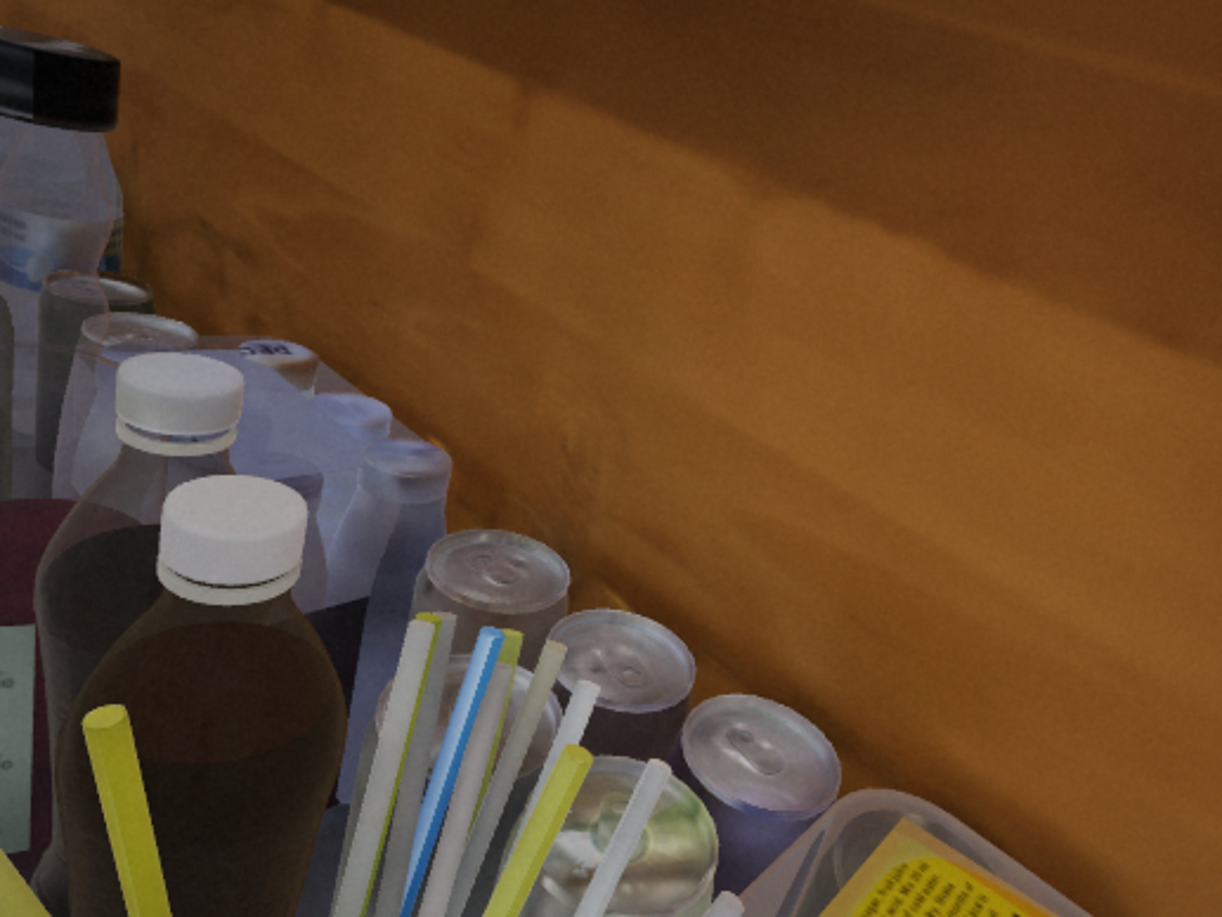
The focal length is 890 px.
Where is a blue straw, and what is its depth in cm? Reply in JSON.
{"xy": [457, 726], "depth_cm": 20.1}
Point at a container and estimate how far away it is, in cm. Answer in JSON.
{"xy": [804, 873], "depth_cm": 23.3}
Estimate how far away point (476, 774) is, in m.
0.201
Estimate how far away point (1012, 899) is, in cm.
24.6
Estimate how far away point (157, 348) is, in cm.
37.7
